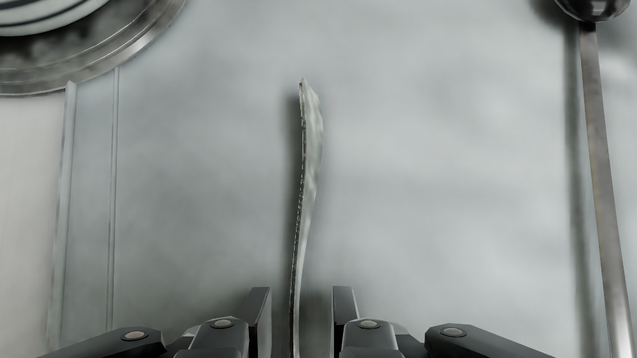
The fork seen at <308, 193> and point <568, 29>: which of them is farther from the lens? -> Point <568, 29>, it's more distant.
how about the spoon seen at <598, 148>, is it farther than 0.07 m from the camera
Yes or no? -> Yes.
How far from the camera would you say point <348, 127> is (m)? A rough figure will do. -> About 0.19 m from the camera.
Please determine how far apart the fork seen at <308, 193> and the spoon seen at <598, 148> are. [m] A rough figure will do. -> About 0.11 m.
